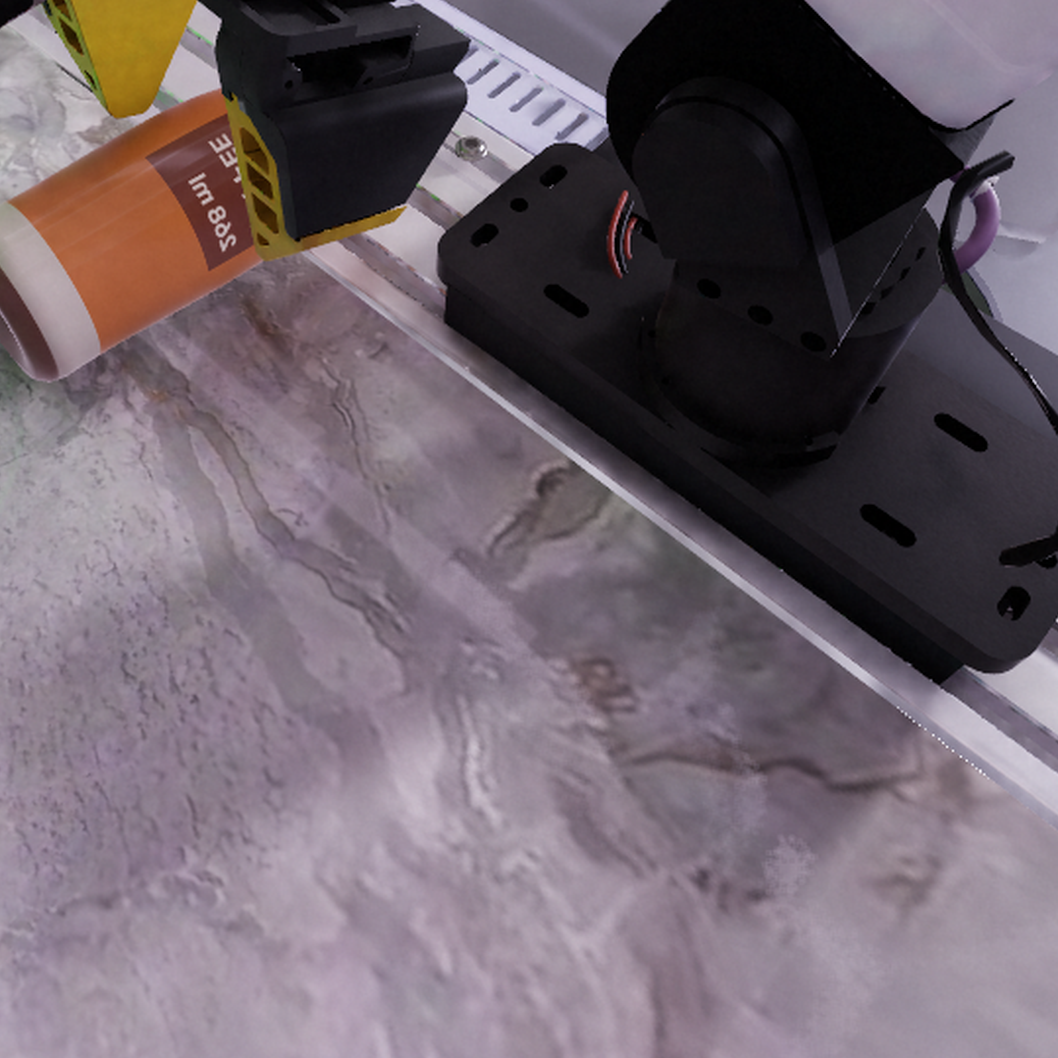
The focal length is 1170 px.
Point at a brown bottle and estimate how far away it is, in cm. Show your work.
Location: (97, 275)
Edges: (76, 159), (166, 317)
Size in pixels = sqrt((166 - 76)**2 + (317 - 159)**2) = 182 px
Physical size ~ 5.5 cm
Distance = focal length * physical size / size in pixels = 1170 * 5.5 / 182 = 35.4 cm
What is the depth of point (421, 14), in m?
0.293
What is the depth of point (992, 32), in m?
0.203
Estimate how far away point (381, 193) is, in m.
0.298
